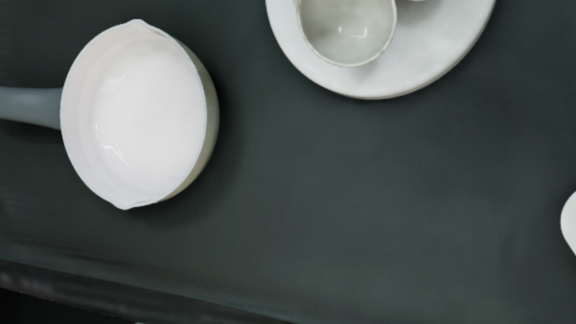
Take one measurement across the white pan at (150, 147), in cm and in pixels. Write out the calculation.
Real size ~ 10.7 cm
Opposite edges: (68, 156), (153, 26)
Size in pixels = sqrt((153 - 68)**2 + (156 - 26)**2) = 155 px
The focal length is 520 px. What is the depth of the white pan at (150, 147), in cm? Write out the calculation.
Distance = focal length * real size / size in pixels = 520 * 10.7 / 155 = 35.9 cm
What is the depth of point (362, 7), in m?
0.28
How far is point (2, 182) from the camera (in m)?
0.42
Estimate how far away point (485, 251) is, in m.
0.30
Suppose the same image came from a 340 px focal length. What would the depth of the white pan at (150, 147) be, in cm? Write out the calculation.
Distance = focal length * real size / size in pixels = 340 * 10.7 / 155 = 23.5 cm
